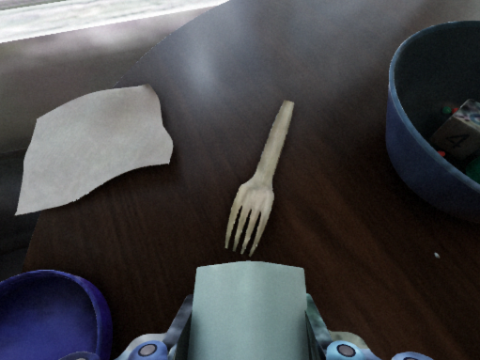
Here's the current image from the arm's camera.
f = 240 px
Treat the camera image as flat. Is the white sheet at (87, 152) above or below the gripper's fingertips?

Above.

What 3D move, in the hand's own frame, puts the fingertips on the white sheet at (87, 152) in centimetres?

Left 14.0cm, up 8.9cm, forward 8.3cm.

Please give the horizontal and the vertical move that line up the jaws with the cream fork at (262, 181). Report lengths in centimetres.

Right 0.9cm, up 6.5cm.

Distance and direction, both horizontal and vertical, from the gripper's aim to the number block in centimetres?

Right 17.1cm, up 11.7cm.

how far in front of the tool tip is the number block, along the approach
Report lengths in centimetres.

6.4cm.

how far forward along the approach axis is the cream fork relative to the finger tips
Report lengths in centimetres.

6.7cm.

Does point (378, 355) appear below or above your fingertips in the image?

Below.

